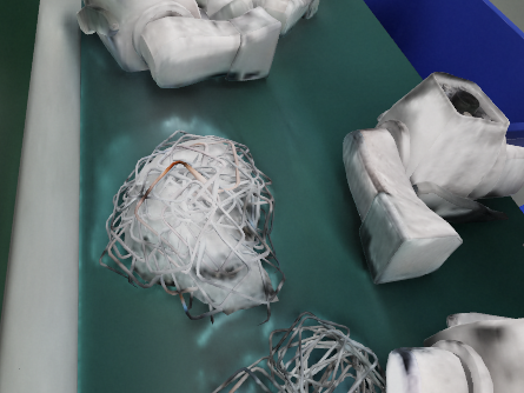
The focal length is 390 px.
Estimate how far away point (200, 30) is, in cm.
37.9
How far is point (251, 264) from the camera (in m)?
0.302
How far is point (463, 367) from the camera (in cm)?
23.7
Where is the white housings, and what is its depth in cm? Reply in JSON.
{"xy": [124, 15], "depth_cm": 37.0}
